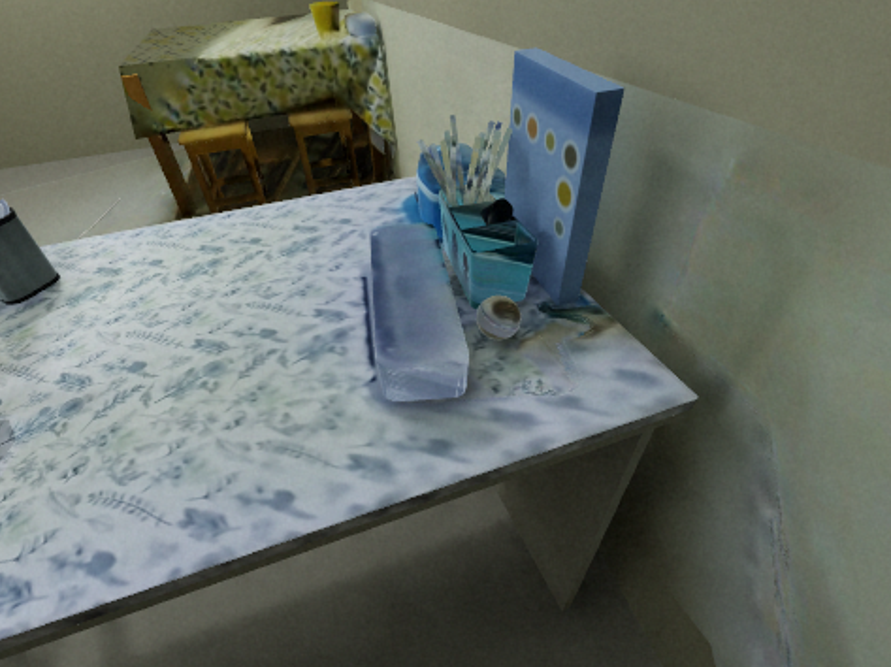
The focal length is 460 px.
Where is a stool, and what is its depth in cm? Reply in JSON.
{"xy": [324, 125], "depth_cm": 223.3}
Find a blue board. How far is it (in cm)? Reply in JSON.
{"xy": [550, 121], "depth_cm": 57.8}
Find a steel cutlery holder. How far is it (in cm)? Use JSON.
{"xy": [19, 274], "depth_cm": 72.3}
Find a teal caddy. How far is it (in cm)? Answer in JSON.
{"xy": [481, 244], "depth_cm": 66.9}
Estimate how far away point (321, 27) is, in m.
2.132
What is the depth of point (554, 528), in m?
0.904
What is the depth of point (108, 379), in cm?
60.5
